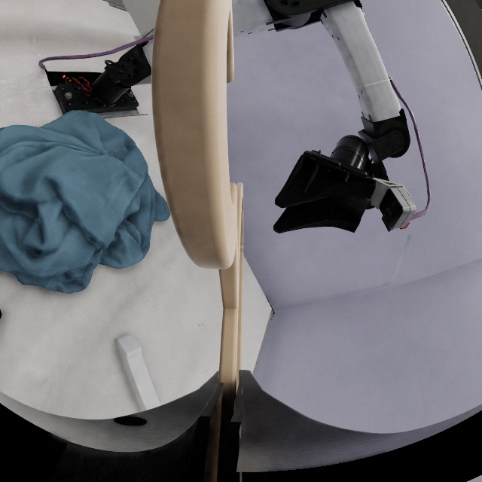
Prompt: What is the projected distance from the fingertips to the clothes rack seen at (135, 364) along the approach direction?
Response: 5.1 inches

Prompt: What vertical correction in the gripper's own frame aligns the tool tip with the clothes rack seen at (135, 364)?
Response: 6.9 inches down

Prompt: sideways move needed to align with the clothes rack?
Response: 5.7 inches left

